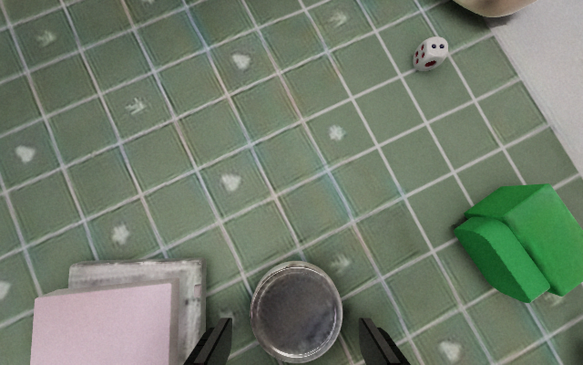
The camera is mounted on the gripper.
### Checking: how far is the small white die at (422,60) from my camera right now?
15.2cm

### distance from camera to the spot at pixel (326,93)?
16.0cm

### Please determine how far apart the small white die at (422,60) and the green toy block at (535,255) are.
16.1cm

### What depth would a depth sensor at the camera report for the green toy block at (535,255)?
12.0cm

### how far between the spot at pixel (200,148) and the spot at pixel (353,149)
13.0cm

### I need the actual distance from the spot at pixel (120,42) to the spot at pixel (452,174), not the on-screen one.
31.2cm

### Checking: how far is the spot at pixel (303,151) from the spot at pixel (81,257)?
19.8cm

